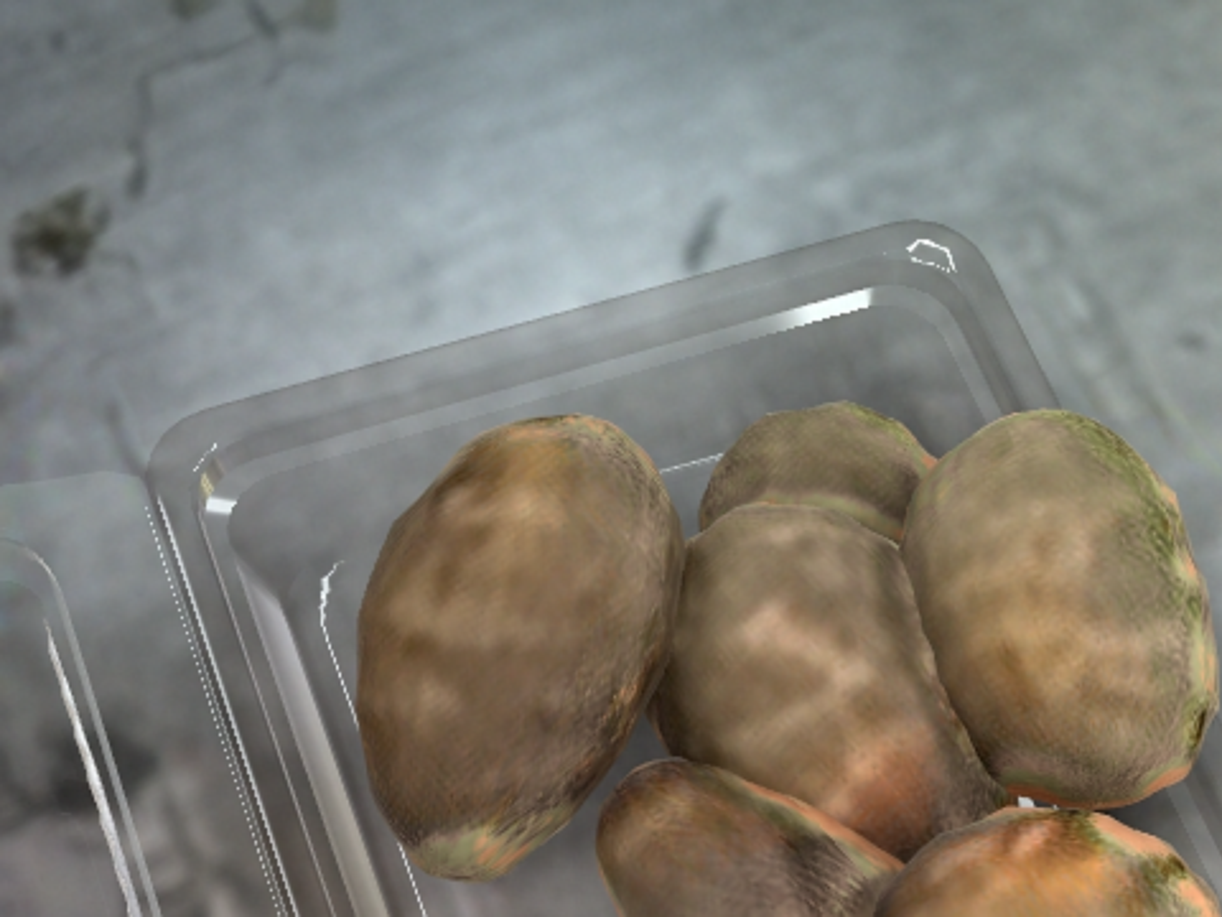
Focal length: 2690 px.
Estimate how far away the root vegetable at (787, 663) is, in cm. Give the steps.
True size ≈ 4.6 cm
Edges: (718, 517), (873, 845)
Apparent size = √((873 − 718)² + (845 − 517)²) = 363 px
Distance from the camera = focal length × true size ÷ apparent size = 2690 × 4.6 ÷ 363 = 34.1 cm
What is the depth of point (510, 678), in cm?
31.6
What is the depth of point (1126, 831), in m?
0.317
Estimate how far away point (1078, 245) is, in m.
0.393
